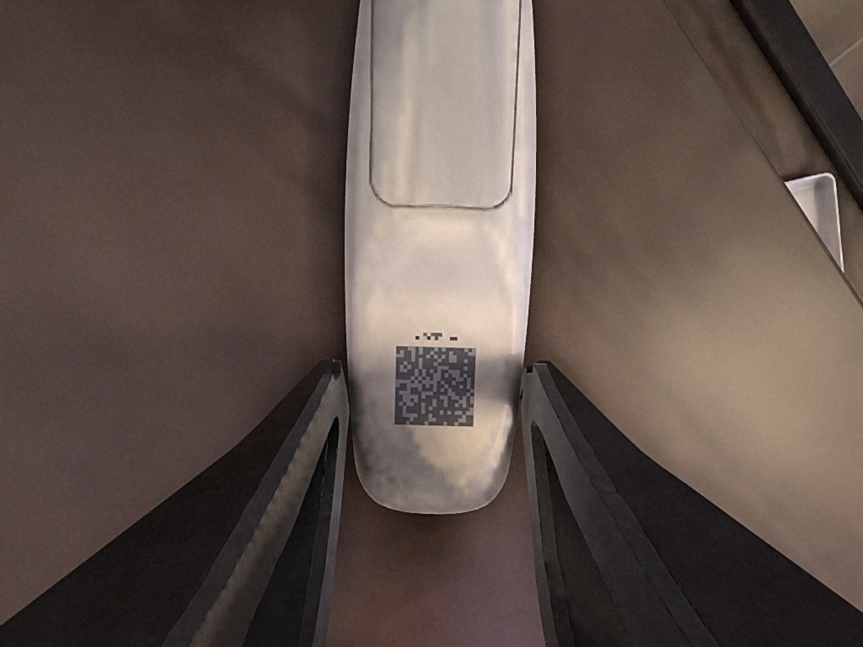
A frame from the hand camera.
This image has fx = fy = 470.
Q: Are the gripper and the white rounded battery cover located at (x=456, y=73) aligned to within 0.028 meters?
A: No.
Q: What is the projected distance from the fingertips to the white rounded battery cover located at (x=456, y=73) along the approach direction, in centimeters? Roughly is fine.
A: 2
